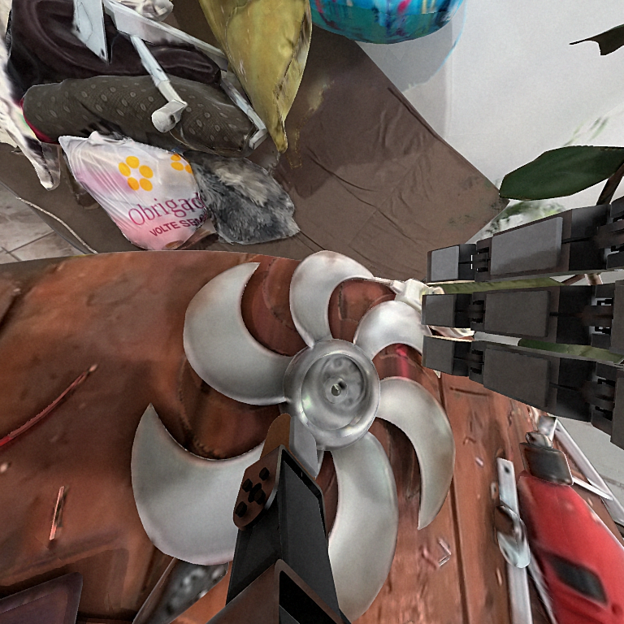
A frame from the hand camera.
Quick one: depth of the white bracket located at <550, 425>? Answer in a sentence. I'd estimate 283 mm.
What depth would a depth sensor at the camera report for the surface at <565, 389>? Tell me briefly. About 101 mm from the camera.
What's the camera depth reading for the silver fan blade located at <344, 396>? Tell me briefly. 172 mm.
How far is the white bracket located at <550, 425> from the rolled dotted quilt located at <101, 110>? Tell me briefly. 983 mm
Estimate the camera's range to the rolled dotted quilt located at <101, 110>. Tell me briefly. Close to 400 mm.
